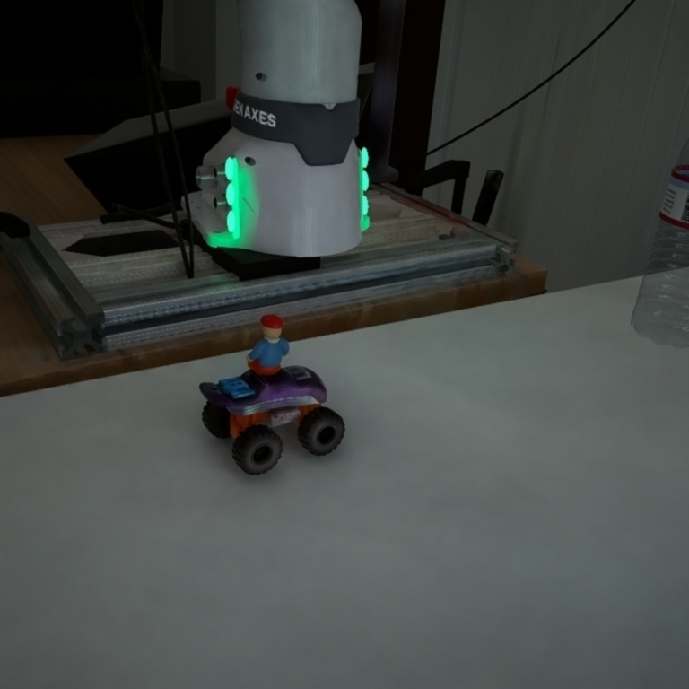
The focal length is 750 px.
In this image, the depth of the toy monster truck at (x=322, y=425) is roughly 42.1 cm.
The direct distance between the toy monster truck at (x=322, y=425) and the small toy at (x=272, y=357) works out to 4.9 cm.
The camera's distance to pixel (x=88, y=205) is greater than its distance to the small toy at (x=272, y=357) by 56.1 cm.
